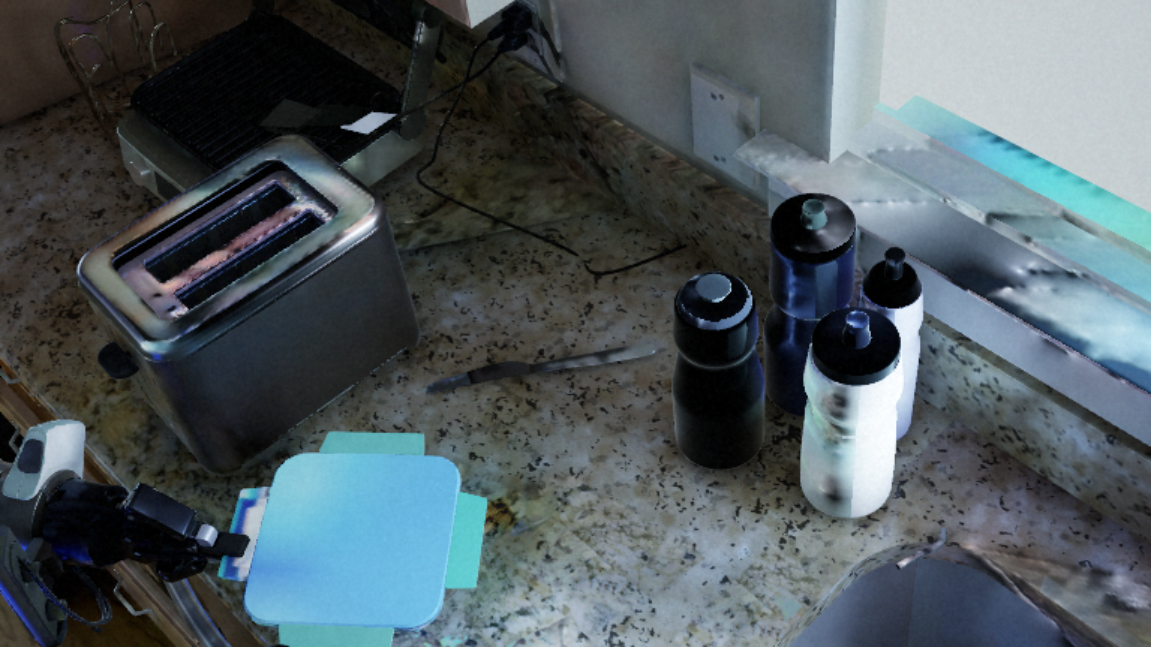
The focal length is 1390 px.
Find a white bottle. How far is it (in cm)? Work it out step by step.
Pixel: (858, 423)
Edge pixels: (803, 429), (896, 437)
Span in the image = sqrt((896 - 803)**2 + (437 - 429)**2) = 93 px
True span ~ 8.0 cm
Depth = focal length * true span / span in the image = 1390 * 8.0 / 93 = 119.6 cm
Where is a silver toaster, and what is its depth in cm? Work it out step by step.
Pixel: (282, 285)
Edge pixels: (133, 383), (385, 205)
Span in the image = sqrt((385 - 133)**2 + (383 - 205)**2) = 309 px
True span ~ 30.3 cm
Depth = focal length * true span / span in the image = 1390 * 30.3 / 309 = 136.3 cm
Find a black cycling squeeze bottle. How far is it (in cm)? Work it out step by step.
Pixel: (727, 418)
Edge pixels: (671, 378), (763, 378)
Span in the image = 763 - 671 = 92 px
True span ~ 8.4 cm
Depth = focal length * true span / span in the image = 1390 * 8.4 / 92 = 126.9 cm
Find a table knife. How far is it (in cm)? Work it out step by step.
Pixel: (435, 387)
Edge pixels: (430, 384), (653, 345)
Span in the image = sqrt((653 - 430)**2 + (384 - 345)**2) = 226 px
True span ~ 23.3 cm
Depth = focal length * true span / span in the image = 1390 * 23.3 / 226 = 143.3 cm
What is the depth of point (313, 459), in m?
1.281
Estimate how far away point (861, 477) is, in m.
1.220
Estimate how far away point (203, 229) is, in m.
1.358
